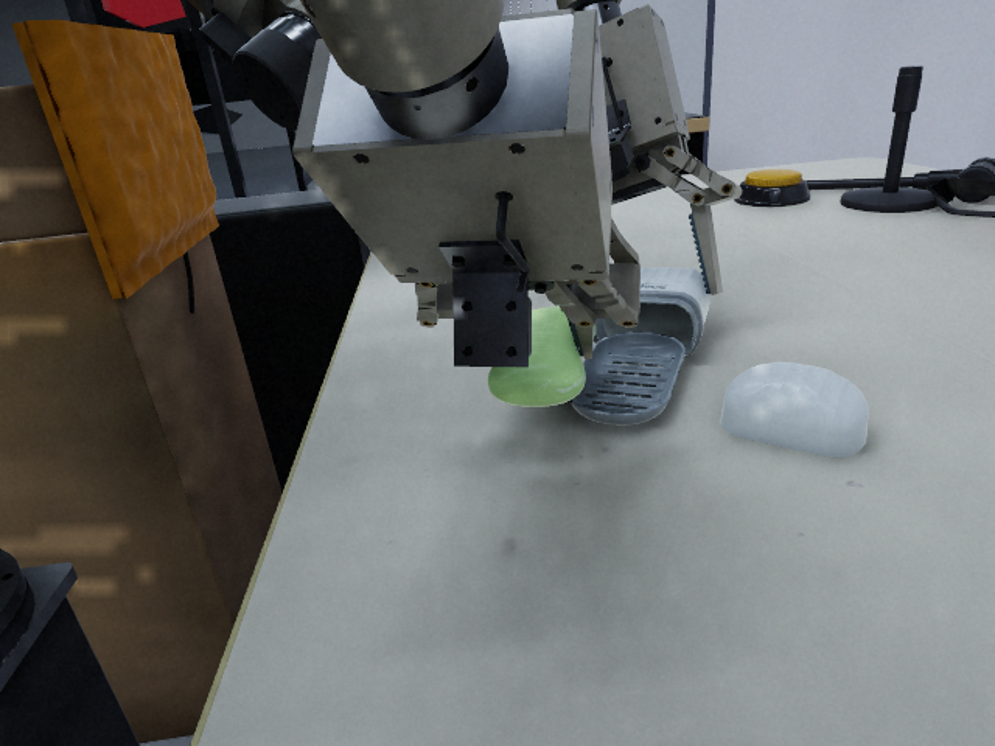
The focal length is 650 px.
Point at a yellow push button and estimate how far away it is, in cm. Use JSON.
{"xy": [779, 190], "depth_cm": 75.7}
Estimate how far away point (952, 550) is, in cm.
24.6
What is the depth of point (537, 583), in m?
0.25
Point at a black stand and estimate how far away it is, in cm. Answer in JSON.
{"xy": [863, 198], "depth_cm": 71.8}
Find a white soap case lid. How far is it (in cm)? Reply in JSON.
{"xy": [820, 398], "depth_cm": 30.3}
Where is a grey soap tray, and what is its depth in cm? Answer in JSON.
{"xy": [645, 348], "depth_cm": 41.8}
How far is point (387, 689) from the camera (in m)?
0.21
